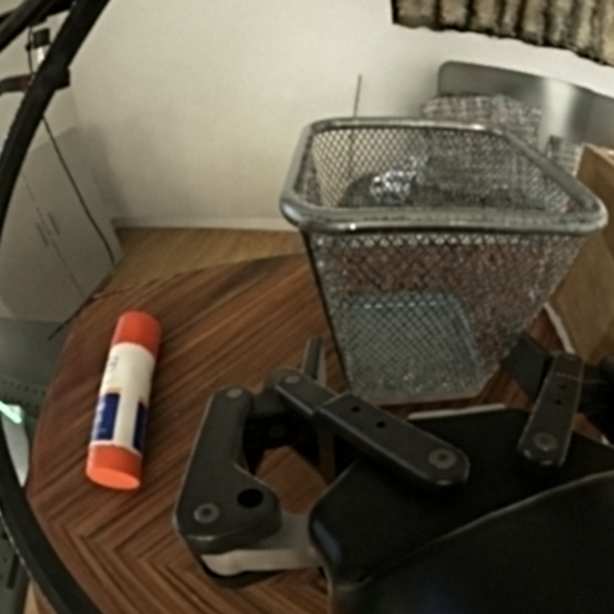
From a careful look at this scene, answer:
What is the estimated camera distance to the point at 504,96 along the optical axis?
0.999 metres

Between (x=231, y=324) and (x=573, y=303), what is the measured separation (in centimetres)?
20.5

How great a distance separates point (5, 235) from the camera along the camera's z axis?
4.184 ft

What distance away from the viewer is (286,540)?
0.206ft

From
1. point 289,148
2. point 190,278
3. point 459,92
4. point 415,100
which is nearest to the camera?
point 190,278

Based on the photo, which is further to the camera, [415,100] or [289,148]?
[289,148]

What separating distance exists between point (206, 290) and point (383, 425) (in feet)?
0.618

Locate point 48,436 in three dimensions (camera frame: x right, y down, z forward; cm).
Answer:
(-16.0, 7.8, 16.3)

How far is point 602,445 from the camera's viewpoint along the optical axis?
61mm

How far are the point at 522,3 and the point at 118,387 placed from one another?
74.39 inches

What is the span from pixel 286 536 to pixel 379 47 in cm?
182.9

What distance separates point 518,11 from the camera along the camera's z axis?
94.2 cm

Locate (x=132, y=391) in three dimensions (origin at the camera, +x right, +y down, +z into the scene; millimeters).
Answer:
(-88, 42, 157)

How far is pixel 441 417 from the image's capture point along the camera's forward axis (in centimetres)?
8.8

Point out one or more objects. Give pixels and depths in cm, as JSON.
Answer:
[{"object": "glue stick", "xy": [113, 453], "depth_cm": 13.0}]

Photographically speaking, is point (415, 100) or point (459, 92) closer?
point (459, 92)

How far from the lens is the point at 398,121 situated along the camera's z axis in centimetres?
13.9

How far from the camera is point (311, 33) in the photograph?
1.347 metres
